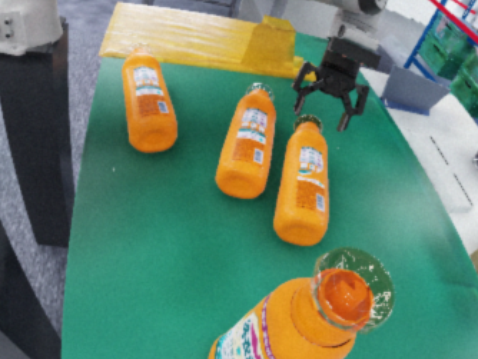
Is the orange bottle at (299, 223)'s width under 1 inch?
=> Nope.
Calculate the distance from the orange bottle at (299, 223) to the yellow sheet at (262, 49). In inches, please. Leave out the unit.
=> 21.7
Work out how far the yellow sheet at (262, 49) is from the camera's viewpoint. In inches, please. Leave out the unit.
=> 36.1
Guess how far the orange bottle at (299, 223) is from the lens. In inches, please. Leave out the unit.
=> 20.8
